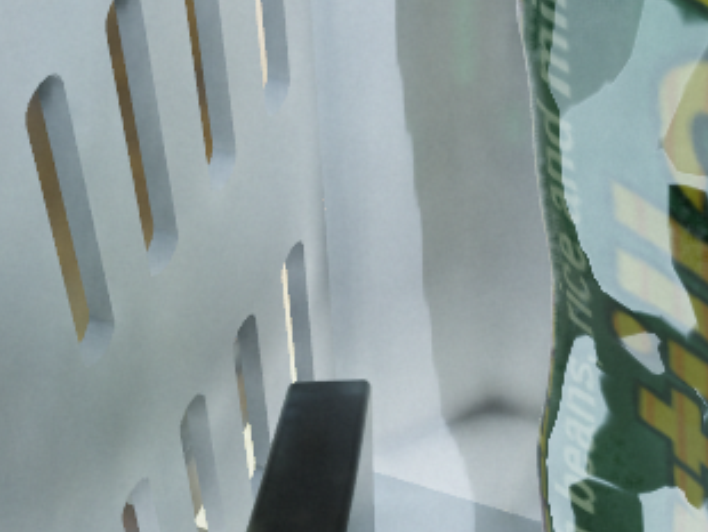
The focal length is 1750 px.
From the viewpoint of this photo, the surface at <263, 329> is nineteen centimetres away.
From the viewpoint of this photo, the surface at <483, 138> is nineteen centimetres away.
From the viewpoint of this photo, the surface at <44, 368> is fourteen centimetres away.
From the viewpoint of this photo, the surface at <350, 307> is twenty-one centimetres away.
